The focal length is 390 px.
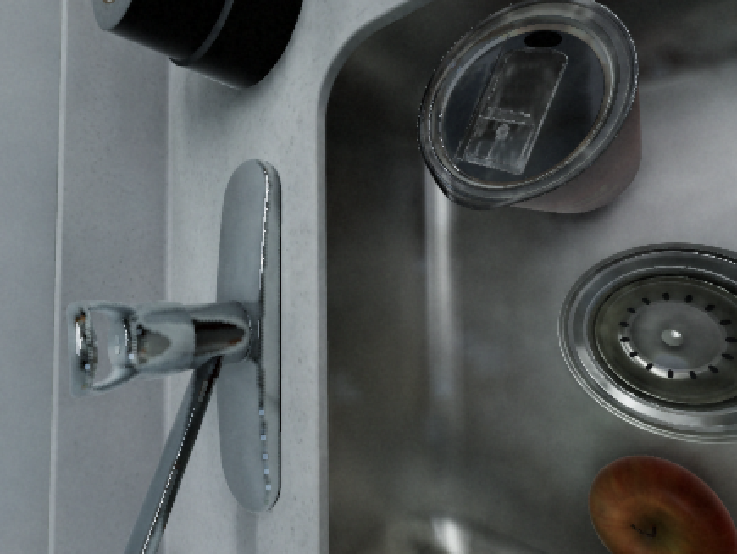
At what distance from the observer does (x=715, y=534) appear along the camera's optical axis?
0.233 metres

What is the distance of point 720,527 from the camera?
23.5 cm

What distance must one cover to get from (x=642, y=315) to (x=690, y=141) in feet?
0.384

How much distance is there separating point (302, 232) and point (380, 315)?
0.098m

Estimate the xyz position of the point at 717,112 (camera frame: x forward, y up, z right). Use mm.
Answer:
(269, 100, 195)

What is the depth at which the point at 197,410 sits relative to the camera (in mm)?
215

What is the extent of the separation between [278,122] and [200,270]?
5.92 inches

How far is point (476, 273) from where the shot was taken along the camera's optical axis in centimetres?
34.9

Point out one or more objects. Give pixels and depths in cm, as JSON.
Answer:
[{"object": "black cylinder", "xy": [234, 46], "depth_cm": 23.9}, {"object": "red apple", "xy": [668, 524], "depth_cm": 24.5}, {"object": "silver faucet spout", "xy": [219, 321], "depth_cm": 24.0}, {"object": "sink drain strainer", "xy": [685, 360], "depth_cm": 30.6}]

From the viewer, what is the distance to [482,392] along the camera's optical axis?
1.144 feet

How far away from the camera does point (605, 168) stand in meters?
0.196

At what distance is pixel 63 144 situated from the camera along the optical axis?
283mm

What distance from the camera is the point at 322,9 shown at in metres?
0.243

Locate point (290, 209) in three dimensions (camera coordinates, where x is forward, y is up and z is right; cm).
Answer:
(26.2, 4.9, -6.0)

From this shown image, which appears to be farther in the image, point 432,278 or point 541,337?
point 432,278

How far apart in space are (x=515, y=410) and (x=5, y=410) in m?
0.403
